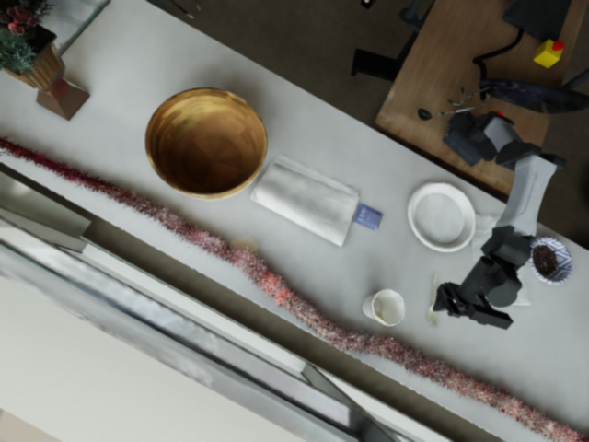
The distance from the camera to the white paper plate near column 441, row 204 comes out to one hundred six centimetres.
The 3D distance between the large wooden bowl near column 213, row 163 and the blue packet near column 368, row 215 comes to forty-eight centimetres.
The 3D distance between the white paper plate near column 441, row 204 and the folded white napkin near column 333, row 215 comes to thirty-six centimetres.
